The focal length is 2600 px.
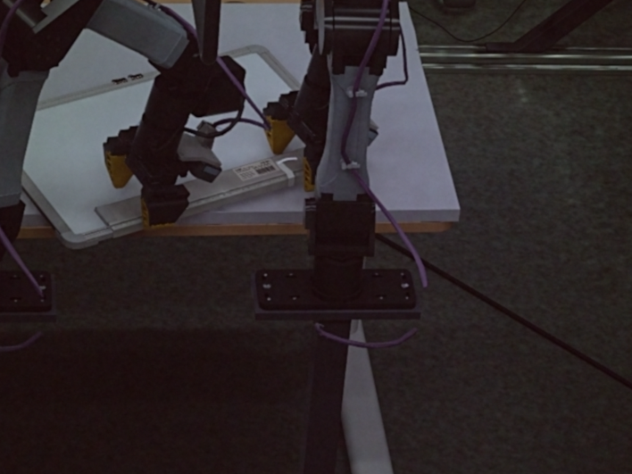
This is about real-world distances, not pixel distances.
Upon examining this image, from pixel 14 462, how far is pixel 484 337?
803 millimetres

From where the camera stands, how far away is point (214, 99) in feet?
10.750

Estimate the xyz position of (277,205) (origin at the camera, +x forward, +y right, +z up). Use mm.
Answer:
(3432, -51, 41)

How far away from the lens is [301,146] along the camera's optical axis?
3522 millimetres

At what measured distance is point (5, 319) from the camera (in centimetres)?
321.4

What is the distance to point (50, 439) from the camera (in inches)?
154.06

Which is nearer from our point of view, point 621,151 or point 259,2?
point 259,2

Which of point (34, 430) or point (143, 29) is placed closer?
point (143, 29)

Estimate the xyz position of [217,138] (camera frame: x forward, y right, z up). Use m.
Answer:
(3.521, -0.134, 0.133)

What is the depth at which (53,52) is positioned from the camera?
302.8 centimetres

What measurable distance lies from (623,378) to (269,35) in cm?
84.1

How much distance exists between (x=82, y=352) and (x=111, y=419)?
0.163m

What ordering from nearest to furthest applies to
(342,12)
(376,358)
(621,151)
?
(342,12) → (376,358) → (621,151)

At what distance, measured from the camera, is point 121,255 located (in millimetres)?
4273

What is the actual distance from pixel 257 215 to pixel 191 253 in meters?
0.880

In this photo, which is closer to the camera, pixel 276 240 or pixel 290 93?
pixel 290 93

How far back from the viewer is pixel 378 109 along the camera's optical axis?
3.624m

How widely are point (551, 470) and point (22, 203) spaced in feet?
3.718

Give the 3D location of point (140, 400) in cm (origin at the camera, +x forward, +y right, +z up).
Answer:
(399.8, -27.0, -25.1)

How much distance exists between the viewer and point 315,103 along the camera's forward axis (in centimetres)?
337.2

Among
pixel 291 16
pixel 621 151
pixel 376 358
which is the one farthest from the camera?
pixel 621 151

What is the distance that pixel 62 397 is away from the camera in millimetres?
3989

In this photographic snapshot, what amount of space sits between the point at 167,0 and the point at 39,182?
0.526m
